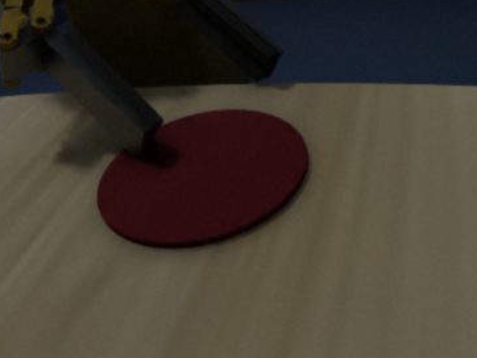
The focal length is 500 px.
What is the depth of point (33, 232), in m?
0.203
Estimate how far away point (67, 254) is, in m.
0.187
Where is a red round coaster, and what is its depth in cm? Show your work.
Position in the image: (199, 180)
Edge pixels: (100, 213), (305, 145)
Apparent size = √((305 - 100)² + (213 - 145)²) = 216 px
Actual size ≈ 8.9 cm
Depth = focal length · actual size / apparent size = 500 · 8.9 / 216 = 20.6 cm
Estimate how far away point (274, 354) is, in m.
0.134
